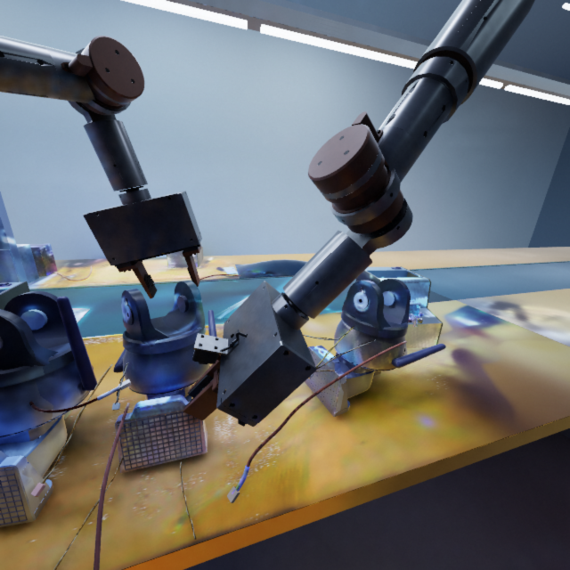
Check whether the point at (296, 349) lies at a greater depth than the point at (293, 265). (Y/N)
N
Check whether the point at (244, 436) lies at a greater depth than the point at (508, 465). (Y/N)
N
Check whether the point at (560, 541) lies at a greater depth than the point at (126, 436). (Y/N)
Y
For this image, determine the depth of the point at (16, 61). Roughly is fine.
24 cm
